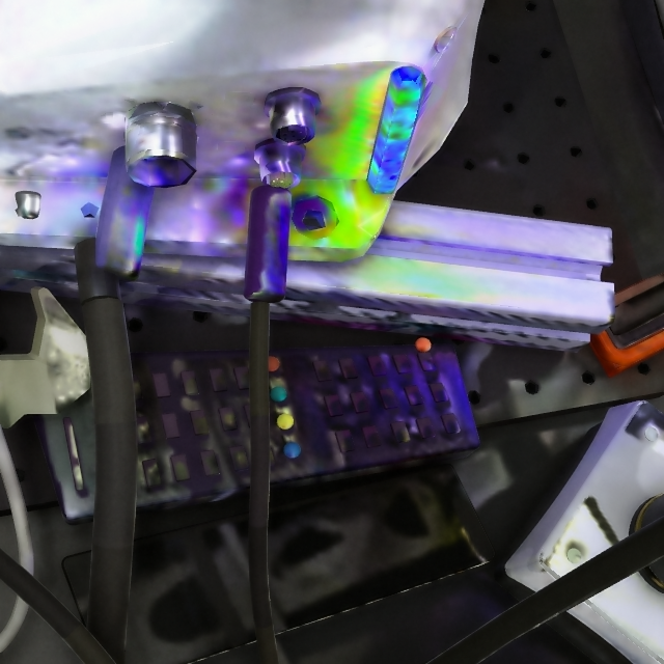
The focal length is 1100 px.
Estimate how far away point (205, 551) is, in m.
0.402
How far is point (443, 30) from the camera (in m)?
0.326
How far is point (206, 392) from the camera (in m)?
0.402
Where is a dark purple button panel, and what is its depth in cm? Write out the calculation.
Pixel: (364, 415)
Edges: (366, 346), (375, 473)
Size in pixels = √((375 − 366)² + (473 − 346)²) = 127 px
Physical size ≈ 4.8 cm
Distance = focal length × physical size / size in pixels = 1100 × 4.8 / 127 = 41.6 cm
